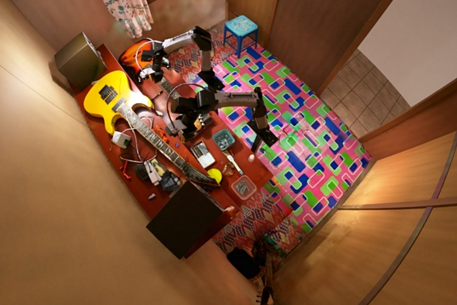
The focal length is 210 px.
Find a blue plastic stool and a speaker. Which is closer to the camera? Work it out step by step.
Blue plastic stool: pixel (245, 26), depth: about 201.1 cm
Speaker: pixel (181, 209), depth: about 65.9 cm
Compare the depths: 65.9 < 201.1
Closer to the camera: speaker
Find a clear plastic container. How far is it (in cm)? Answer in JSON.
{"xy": [253, 188], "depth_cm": 121.7}
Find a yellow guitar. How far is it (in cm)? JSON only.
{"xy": [111, 89], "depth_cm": 96.8}
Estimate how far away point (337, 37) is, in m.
1.484
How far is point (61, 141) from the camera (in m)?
0.599
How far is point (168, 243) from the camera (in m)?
0.633
